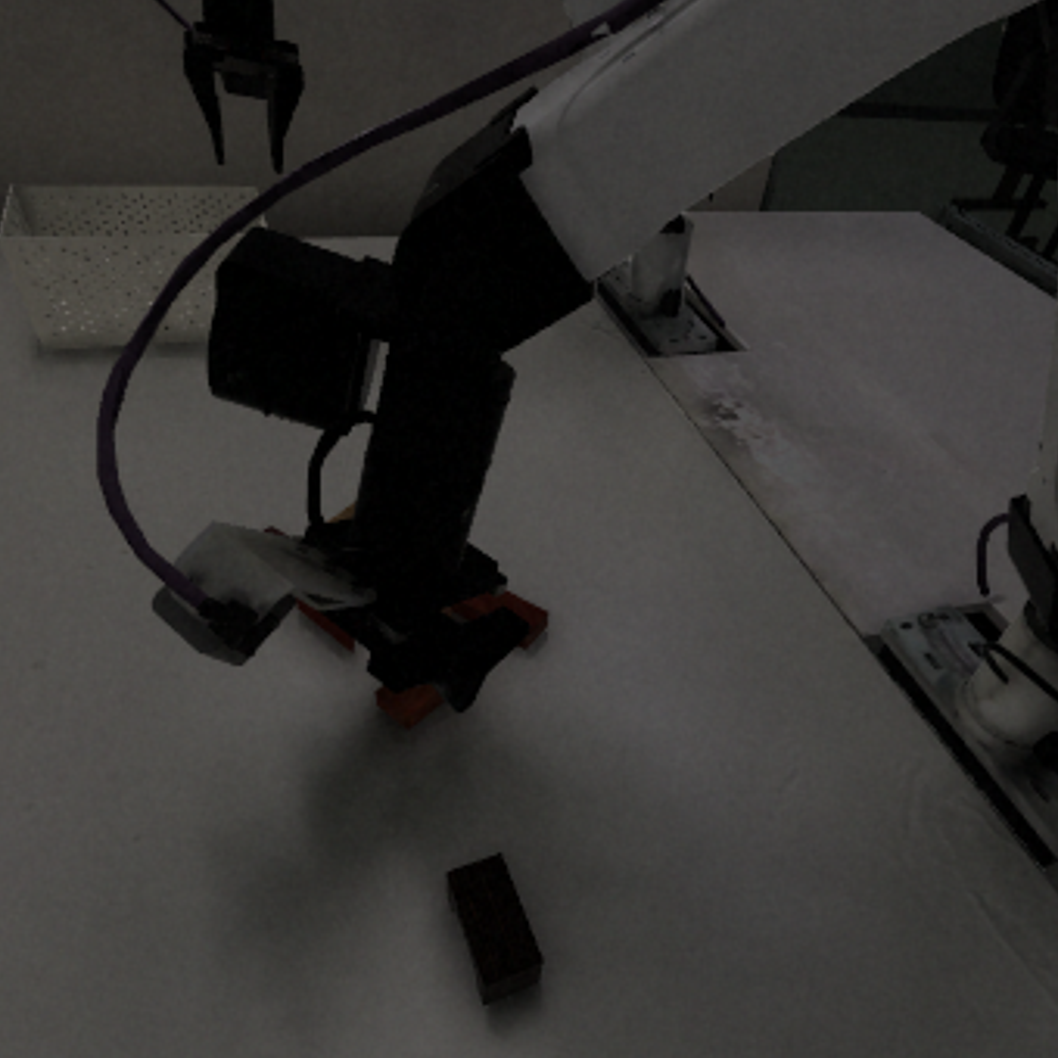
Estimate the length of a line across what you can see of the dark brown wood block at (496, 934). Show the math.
Real size ≈ 6.4 cm
Endpoints: (473, 862), (516, 992)
Size in the image = √((516 − 473)² + (992 − 862)²) = 137 px
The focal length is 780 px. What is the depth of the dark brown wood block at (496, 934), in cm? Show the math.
Depth = focal length × real size ÷ size in the image = 780 × 6.4 ÷ 137 = 36.4 cm
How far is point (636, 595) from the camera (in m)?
0.586
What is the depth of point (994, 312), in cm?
104.8
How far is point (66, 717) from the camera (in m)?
0.453
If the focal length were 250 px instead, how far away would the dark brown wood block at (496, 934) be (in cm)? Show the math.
Depth = focal length × real size ÷ size in the image = 250 × 6.4 ÷ 137 = 11.7 cm
